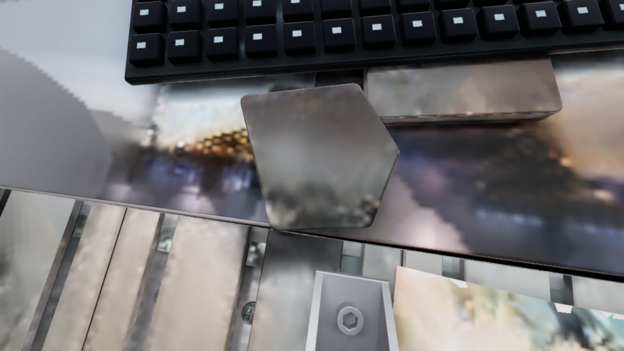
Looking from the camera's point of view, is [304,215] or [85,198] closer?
[304,215]

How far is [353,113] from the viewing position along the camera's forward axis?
4.03 inches

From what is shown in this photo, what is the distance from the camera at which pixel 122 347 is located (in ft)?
0.305

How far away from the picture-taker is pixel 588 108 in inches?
4.78

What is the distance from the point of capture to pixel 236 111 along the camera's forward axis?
128 mm

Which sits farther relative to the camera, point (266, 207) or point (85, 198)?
point (85, 198)

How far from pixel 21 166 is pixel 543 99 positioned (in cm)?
26.4

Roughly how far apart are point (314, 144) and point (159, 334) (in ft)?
0.317

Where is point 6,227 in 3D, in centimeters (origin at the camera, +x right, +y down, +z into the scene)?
(-13.4, 2.3, 10.5)

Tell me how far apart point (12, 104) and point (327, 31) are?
0.591ft

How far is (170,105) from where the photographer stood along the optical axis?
0.429 ft

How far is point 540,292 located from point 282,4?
0.541 ft

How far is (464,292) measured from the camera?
0.288ft

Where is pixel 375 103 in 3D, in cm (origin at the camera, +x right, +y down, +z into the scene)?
(3.0, -3.4, 11.4)

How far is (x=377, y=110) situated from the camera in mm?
113

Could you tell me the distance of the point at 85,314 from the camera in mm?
96
